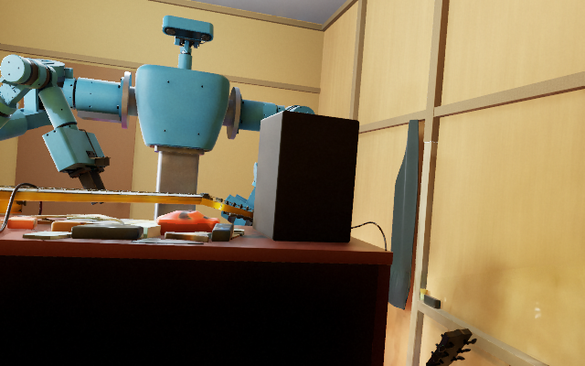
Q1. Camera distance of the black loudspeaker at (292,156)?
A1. roughly 80 cm

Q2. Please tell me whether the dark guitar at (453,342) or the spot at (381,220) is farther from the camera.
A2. the spot at (381,220)

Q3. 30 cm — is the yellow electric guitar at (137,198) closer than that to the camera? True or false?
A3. false

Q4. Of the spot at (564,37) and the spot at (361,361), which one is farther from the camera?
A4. the spot at (564,37)

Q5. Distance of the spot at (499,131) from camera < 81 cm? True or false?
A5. false

